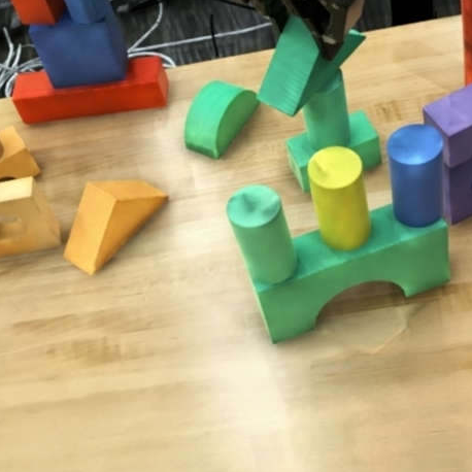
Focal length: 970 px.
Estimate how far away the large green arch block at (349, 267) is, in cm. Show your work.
Actual size ≈ 15.2 cm
Opposite edges: (256, 300), (448, 232)
Apparent size = √((448 - 256)² + (300 - 232)²) = 204 px
Distance = focal length × actual size / apparent size = 970 × 15.2 / 204 = 72.3 cm
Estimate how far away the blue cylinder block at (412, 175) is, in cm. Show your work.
Actual size ≈ 3.8 cm
Opposite edges: (389, 177), (444, 174)
Apparent size = √((444 - 389)² + (177 - 174)²) = 55 px
Distance = focal length × actual size / apparent size = 970 × 3.8 / 55 = 67.0 cm
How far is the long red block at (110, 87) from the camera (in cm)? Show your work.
Actual size ≈ 15.5 cm
Opposite edges: (12, 100), (168, 80)
Apparent size = √((168 - 12)² + (100 - 80)²) = 157 px
Distance = focal length × actual size / apparent size = 970 × 15.5 / 157 = 95.8 cm
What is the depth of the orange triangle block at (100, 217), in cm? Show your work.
Actual size ≈ 9.9 cm
Opposite edges: (64, 256), (138, 179)
Apparent size = √((138 - 64)² + (256 - 179)²) = 107 px
Distance = focal length × actual size / apparent size = 970 × 9.9 / 107 = 89.7 cm
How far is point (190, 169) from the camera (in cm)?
90.9
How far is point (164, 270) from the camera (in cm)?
84.0
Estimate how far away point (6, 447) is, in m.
0.760
